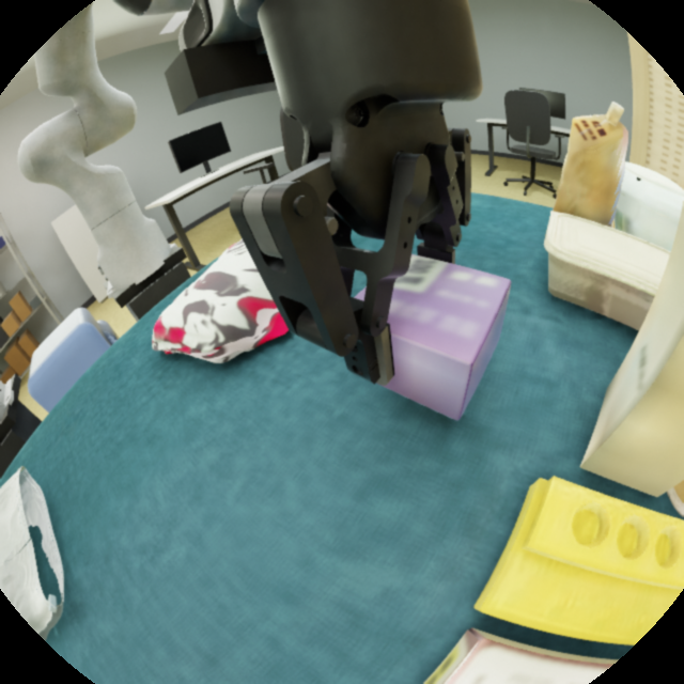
Which of the brown pouch seen at (599, 167) and the point at (114, 389) is at the front, depth-wise?
=> the brown pouch seen at (599, 167)
The purple box seen at (429, 300) is how far from the camera?
=> Around 13.3cm.
How far back from the lens is the beige lidded box seen at (634, 304)?
=> Approximately 16.1cm.
Checking: how far is the yellow block seen at (590, 549) from my camera right now?
=> Maybe 7.6cm.
